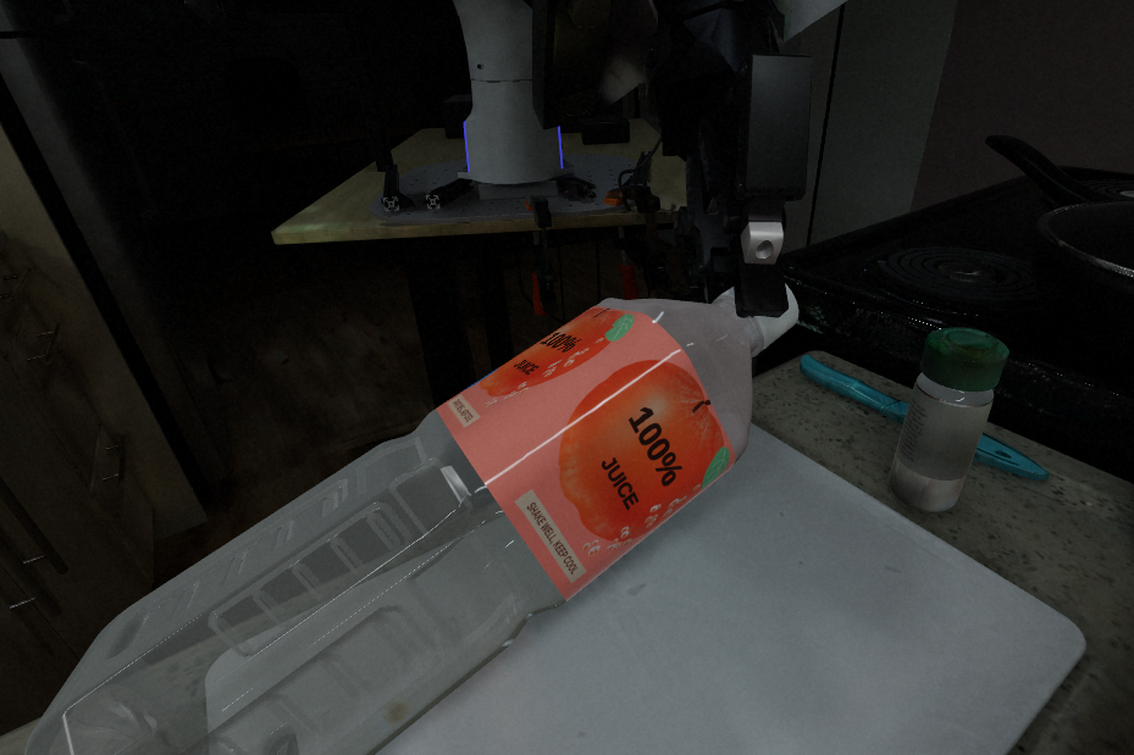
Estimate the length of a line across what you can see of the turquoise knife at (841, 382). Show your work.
True size ≈ 8.3 cm
Edge pixels: (799, 363), (888, 405)
Size in pixels = sqrt((888 - 799)^2 + (405 - 363)^2) = 98 px
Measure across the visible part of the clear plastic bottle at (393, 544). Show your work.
True size ≈ 9.0 cm
Edge pixels: (343, 467), (476, 671)
Size in pixels = sqrt((476 - 343)^2 + (671 - 467)^2) = 244 px
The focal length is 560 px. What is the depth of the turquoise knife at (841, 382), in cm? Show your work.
Depth = focal length * true size / size in pixels = 560 * 8.3 / 98 = 47.4 cm
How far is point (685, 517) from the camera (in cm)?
35.4
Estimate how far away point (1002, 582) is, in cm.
30.4
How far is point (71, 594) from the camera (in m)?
0.893
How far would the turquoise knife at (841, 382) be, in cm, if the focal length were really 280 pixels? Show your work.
Depth = focal length * true size / size in pixels = 280 * 8.3 / 98 = 23.7 cm
